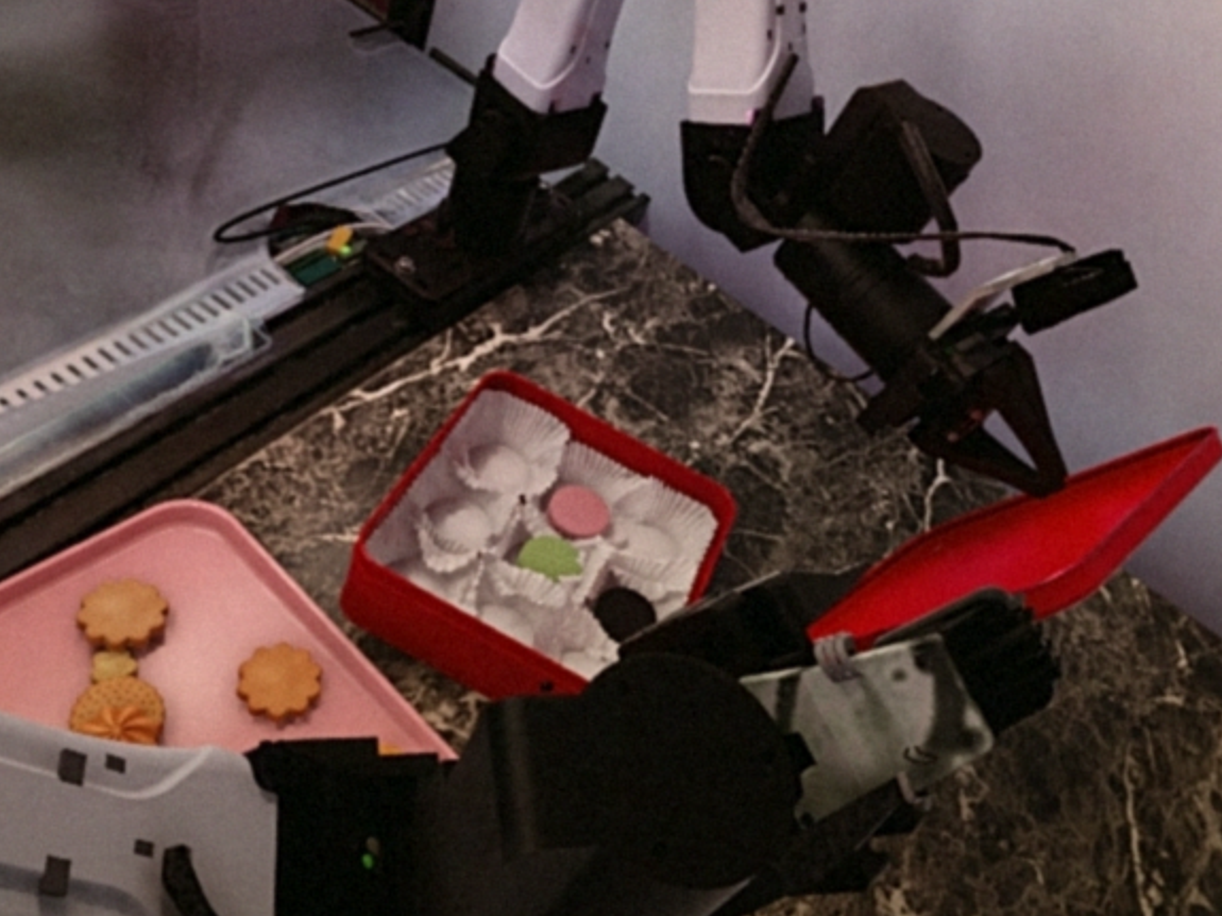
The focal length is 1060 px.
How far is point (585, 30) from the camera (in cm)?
67.6
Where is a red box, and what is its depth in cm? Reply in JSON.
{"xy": [451, 645], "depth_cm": 57.6}
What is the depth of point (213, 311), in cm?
71.2
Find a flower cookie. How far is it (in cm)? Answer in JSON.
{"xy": [141, 608], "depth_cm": 54.5}
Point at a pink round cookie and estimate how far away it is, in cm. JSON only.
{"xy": [572, 517], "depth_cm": 68.2}
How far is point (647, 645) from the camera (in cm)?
37.5
